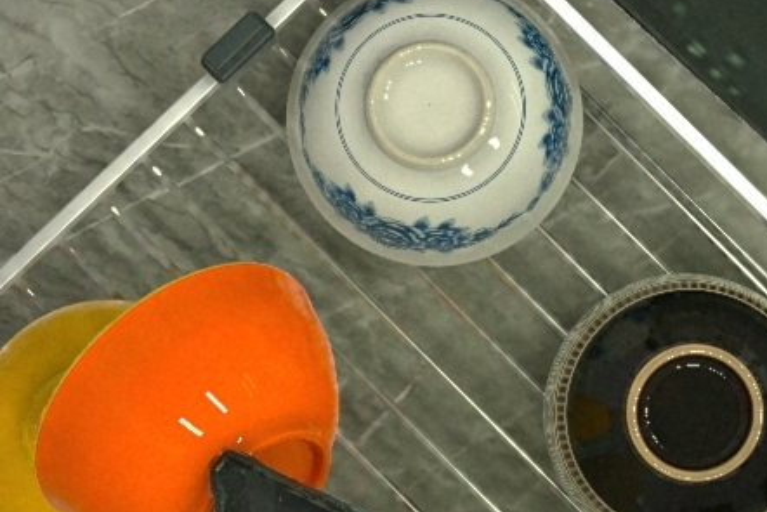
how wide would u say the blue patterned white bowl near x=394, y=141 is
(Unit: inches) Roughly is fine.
5

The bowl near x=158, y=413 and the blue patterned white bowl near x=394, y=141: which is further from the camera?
blue patterned white bowl

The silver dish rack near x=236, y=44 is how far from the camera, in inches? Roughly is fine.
41

